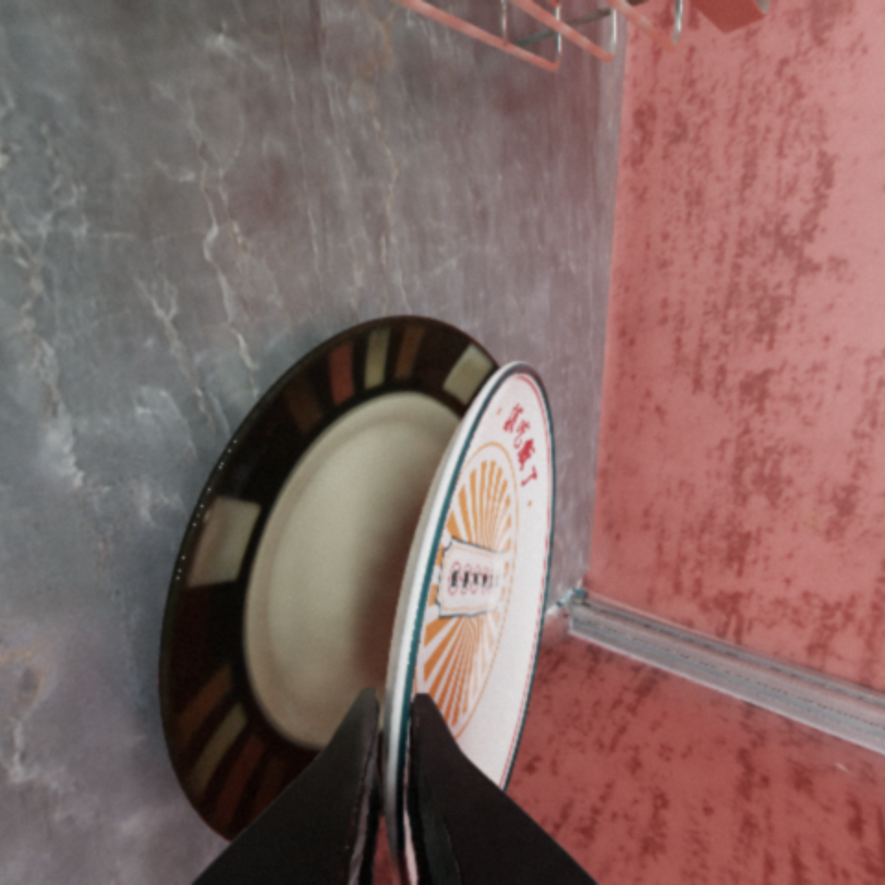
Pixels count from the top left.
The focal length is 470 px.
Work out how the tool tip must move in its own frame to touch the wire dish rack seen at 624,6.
8.4cm to the right; 21.5cm up; 9.0cm forward
